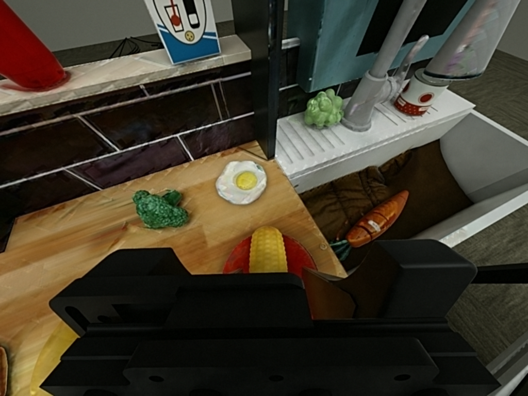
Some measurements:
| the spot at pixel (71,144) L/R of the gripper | Left |
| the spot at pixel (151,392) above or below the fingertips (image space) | Below |
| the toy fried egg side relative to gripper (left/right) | Left |
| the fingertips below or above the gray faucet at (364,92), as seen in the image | Below |
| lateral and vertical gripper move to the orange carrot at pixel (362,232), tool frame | 16.0 centimetres to the right and 4.3 centimetres down |
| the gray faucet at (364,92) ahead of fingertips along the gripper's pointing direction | 16.6 centimetres |
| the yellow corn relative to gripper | 1.0 centimetres to the left, 2.6 centimetres up and 0.7 centimetres forward |
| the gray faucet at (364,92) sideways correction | 13.3 centimetres to the right |
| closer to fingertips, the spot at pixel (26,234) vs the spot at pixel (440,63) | The spot at pixel (440,63) |
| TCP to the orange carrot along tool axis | 11.7 centimetres |
